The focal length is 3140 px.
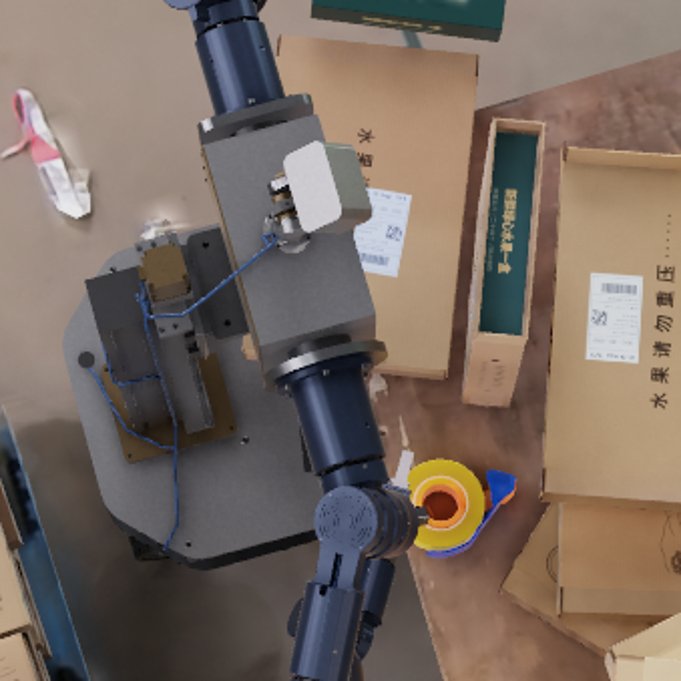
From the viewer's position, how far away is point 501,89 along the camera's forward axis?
567.6 centimetres

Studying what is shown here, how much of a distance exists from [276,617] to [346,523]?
1308 millimetres

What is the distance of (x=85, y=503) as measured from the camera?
552.6 centimetres

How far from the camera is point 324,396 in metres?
4.254

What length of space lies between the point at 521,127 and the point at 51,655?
1421mm

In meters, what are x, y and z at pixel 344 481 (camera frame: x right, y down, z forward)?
(0.005, 0.189, 4.236)

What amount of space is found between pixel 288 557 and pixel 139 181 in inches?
28.80

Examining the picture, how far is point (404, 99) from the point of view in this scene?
190.21 inches

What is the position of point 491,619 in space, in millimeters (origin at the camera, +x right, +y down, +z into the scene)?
(226, 420, 4742)

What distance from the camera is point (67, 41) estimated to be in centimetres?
570.3

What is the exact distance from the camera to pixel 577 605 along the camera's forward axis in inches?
180.96

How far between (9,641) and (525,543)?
2.756 ft

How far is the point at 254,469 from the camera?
512.1 centimetres

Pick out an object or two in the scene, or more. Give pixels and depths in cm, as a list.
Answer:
- flat cardboard box (635, 238): 463.6 cm

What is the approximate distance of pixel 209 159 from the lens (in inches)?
168.17
